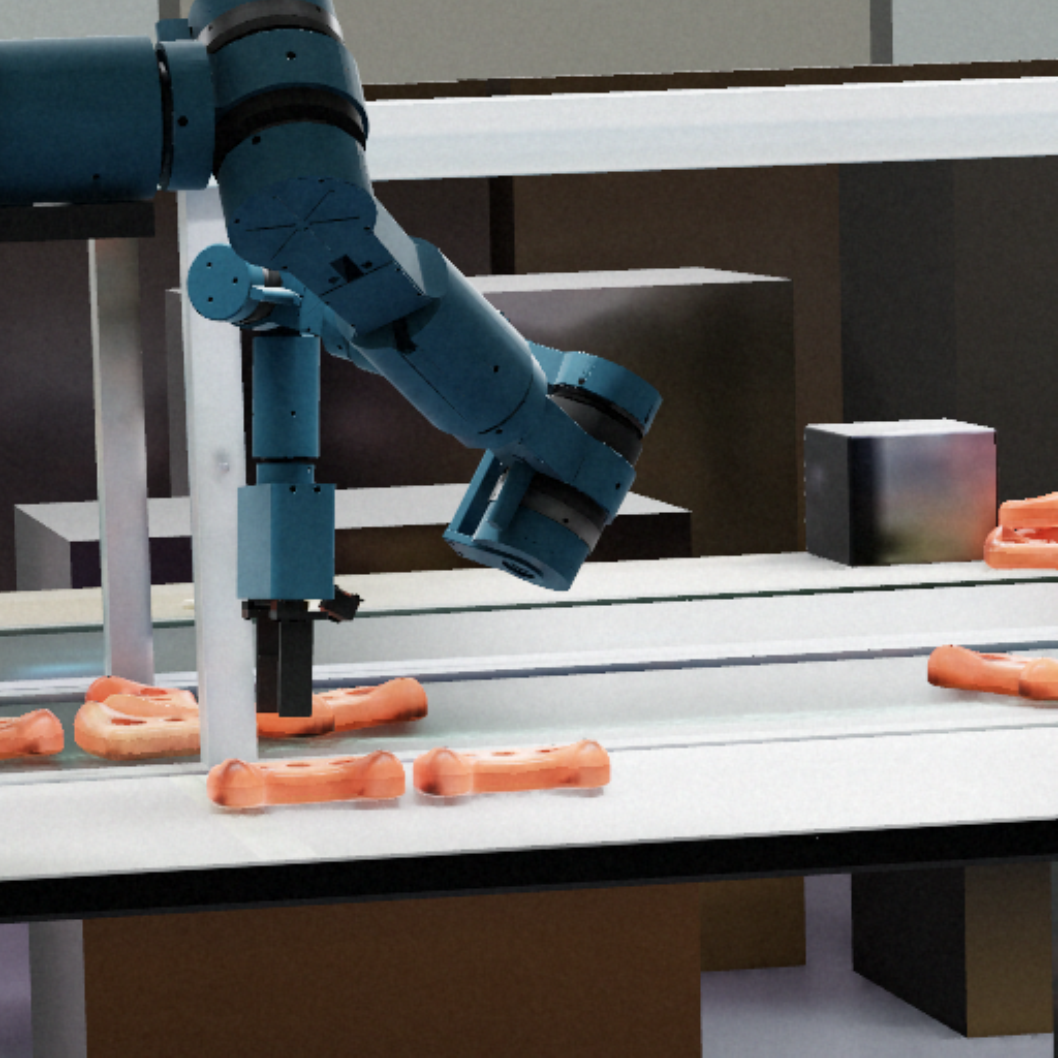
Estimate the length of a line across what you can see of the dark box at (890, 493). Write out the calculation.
Real size ≈ 20.4 cm
Opposite edges: (806, 496), (997, 490)
Size in the image = √((997 - 806)² + (496 - 490)²) = 191 px
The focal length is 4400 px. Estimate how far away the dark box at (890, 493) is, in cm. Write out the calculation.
Distance from the camera = focal length × real size / size in the image = 4400 × 20.4 / 191 = 469.9 cm
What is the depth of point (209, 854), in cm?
298.7
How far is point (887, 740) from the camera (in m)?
3.380
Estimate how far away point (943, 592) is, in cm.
431.3
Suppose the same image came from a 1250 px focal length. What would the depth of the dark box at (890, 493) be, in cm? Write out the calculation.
Distance from the camera = focal length × real size / size in the image = 1250 × 20.4 / 191 = 133.5 cm
